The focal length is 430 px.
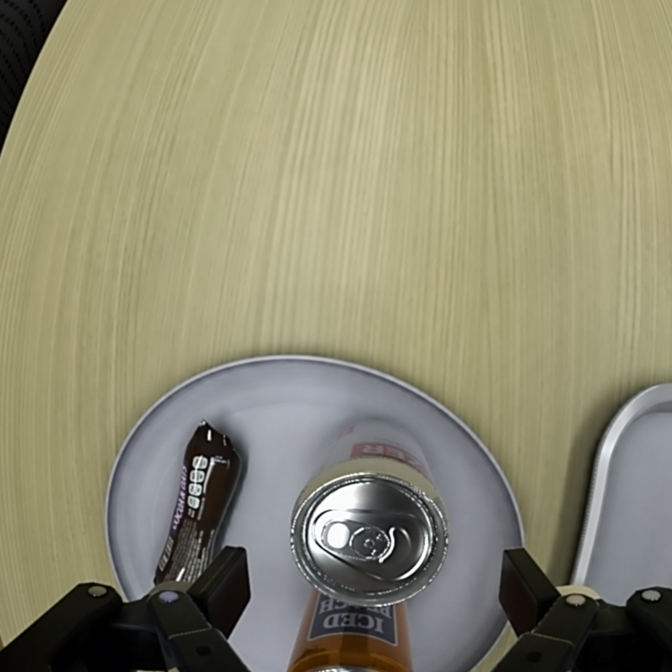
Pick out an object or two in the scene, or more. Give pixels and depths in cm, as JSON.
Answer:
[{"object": "silver soda can", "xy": [361, 526], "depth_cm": 13.7}, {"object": "dark wrapped snack bar", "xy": [193, 512], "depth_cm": 22.5}]

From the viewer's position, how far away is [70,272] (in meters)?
0.269

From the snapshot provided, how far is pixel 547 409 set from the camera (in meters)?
0.234

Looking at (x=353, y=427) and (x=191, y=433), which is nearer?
(x=353, y=427)

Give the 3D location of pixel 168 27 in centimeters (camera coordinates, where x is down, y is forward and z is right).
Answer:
(-24.7, 27.3, -14.7)

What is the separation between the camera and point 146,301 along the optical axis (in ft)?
0.858

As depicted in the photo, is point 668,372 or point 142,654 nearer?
point 142,654

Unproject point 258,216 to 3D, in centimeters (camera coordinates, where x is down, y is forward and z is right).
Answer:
(-7.3, 25.6, -4.9)

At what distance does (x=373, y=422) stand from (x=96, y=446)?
193 mm

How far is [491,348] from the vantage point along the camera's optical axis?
0.784 feet

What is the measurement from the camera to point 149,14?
0.277 meters

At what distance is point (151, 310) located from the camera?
26.1 centimetres

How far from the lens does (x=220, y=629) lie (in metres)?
0.100

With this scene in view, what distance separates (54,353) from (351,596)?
0.258 m

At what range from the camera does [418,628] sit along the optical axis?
233 mm

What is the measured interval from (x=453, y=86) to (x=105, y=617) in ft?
1.045

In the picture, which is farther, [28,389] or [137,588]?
[28,389]

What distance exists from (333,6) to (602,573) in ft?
1.484
